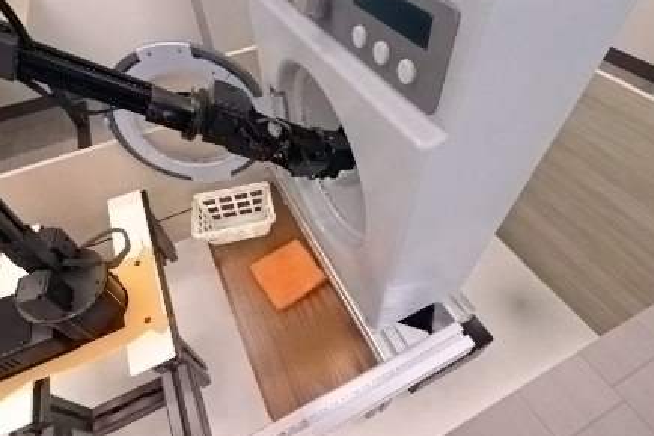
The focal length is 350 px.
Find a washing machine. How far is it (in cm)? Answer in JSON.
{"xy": [458, 35], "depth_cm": 19.3}
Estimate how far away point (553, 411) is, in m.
1.21
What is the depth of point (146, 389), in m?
0.56
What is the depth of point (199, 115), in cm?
29.6
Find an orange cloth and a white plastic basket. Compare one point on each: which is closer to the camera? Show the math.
Orange cloth: at (285, 284), depth ≈ 59.1 cm
White plastic basket: at (225, 227), depth ≈ 68.4 cm
Depths: 59.1 < 68.4
Answer: orange cloth
